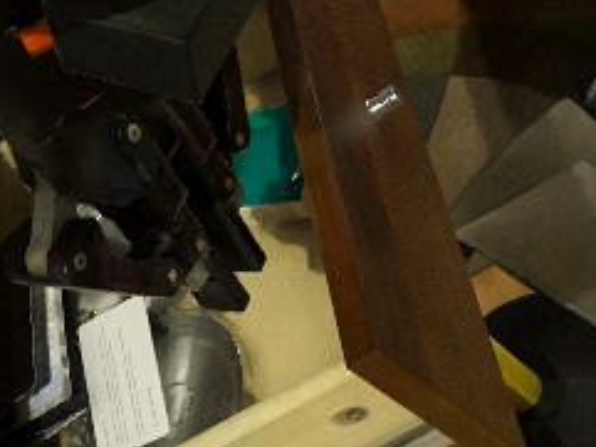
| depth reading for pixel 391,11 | 222.4 cm |
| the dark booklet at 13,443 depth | 63.8 cm |
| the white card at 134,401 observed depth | 61.8 cm |
